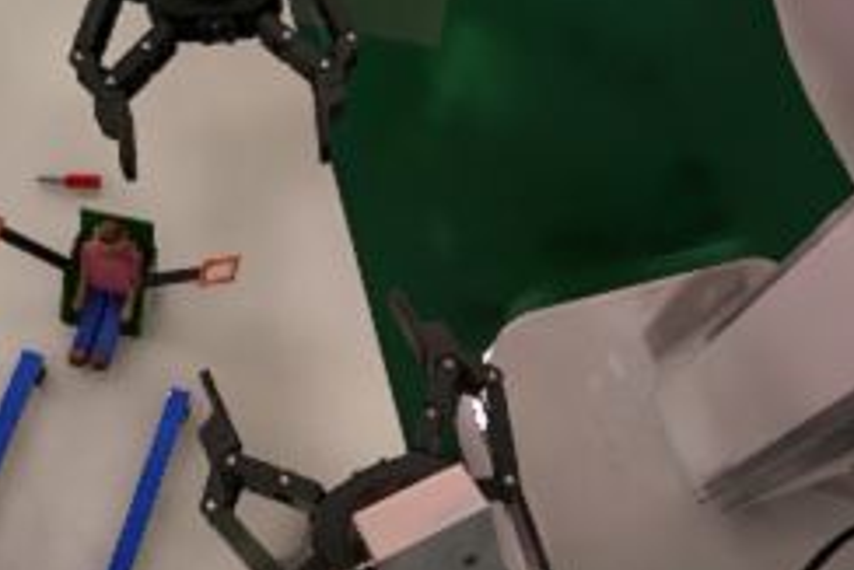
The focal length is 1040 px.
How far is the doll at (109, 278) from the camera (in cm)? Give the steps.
Real span ≈ 12.4 cm
Edge pixels: (97, 370), (117, 224)
Apparent span = √((117 - 97)² + (370 - 224)²) = 147 px
Depth = focal length × real span / apparent span = 1040 × 12.4 / 147 = 87.7 cm
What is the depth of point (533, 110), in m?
2.041
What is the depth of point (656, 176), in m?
2.021
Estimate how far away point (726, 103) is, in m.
2.136
